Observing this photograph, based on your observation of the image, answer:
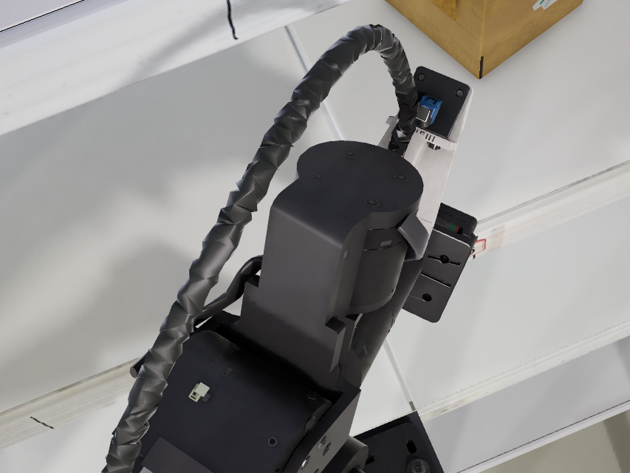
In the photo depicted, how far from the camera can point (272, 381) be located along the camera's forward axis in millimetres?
335

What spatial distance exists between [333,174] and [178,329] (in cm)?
11.9

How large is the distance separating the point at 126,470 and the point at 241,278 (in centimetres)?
11.2

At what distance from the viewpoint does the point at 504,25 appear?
0.677 metres

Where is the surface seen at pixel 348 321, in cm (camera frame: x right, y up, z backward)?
(1.5, -3.9, -35.6)

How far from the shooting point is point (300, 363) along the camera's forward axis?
1.169 feet

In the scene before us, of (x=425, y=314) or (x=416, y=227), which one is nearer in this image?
(x=416, y=227)

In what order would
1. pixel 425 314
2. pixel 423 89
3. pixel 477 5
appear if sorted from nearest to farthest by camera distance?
pixel 423 89, pixel 425 314, pixel 477 5

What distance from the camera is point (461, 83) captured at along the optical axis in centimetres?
40.0

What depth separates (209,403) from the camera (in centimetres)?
32.6

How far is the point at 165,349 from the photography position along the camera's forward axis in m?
0.251

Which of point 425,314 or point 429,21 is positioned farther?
point 429,21

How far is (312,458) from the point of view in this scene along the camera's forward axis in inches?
13.02

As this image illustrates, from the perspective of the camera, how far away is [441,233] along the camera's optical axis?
0.440 metres

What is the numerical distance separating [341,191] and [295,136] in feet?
0.255

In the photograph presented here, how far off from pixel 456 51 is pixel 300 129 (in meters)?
0.498

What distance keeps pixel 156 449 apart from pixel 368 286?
4.45 inches

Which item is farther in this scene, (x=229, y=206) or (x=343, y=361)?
(x=343, y=361)

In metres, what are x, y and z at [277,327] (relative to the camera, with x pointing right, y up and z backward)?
(-0.017, -0.041, -0.354)

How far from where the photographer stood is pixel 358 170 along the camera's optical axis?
1.137 feet

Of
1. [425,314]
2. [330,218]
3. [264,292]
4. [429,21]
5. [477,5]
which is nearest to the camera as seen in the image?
[330,218]

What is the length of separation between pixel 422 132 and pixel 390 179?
73 mm

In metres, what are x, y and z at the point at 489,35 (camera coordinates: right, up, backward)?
(0.150, 0.172, -0.674)
